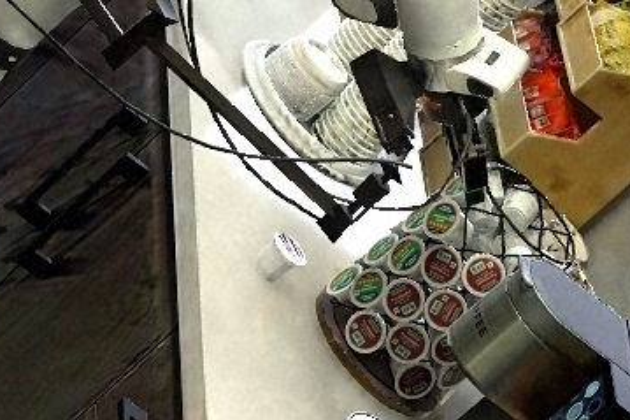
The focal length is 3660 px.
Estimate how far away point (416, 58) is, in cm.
392.6
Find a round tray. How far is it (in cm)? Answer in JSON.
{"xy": [257, 83], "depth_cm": 461.7}
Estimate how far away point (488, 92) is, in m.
3.92
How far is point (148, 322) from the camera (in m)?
4.26
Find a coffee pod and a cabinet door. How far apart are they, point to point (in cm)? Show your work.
Coffee pod: pixel (276, 253), depth: about 428.3 cm
Cabinet door: pixel (37, 341), depth: about 447.0 cm
Gap across the image: about 31.3 cm
Depth gap = 447.0 - 428.3 = 18.7 cm
Straight-line distance = sqrt(gap across the image^2 + depth gap^2) = sqrt(31.3^2 + 18.7^2) = 36.5 cm
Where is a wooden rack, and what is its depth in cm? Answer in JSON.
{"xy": [611, 108], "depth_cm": 470.1}
